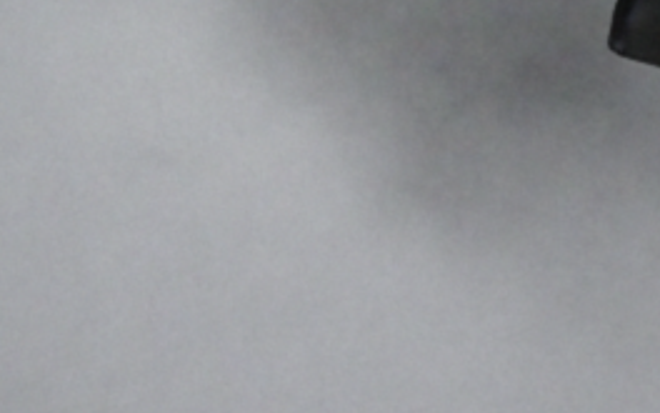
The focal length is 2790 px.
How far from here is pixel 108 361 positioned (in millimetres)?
645

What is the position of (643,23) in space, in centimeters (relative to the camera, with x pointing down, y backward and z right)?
(-3.2, -48.9, 5.5)

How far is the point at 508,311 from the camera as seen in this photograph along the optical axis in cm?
64.3

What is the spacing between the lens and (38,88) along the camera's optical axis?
2.281 feet

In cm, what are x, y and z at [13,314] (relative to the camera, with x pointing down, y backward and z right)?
(2.5, -65.5, -7.4)

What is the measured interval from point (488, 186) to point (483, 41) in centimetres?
4.5

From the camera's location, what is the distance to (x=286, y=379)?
2.092 ft

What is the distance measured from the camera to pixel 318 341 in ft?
2.109

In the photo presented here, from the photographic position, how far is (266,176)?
673 millimetres

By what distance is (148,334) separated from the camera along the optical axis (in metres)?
0.649

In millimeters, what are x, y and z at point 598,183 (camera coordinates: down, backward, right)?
(-5, -662, 64)

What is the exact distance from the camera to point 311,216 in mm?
664

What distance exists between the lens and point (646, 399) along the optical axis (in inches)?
24.63
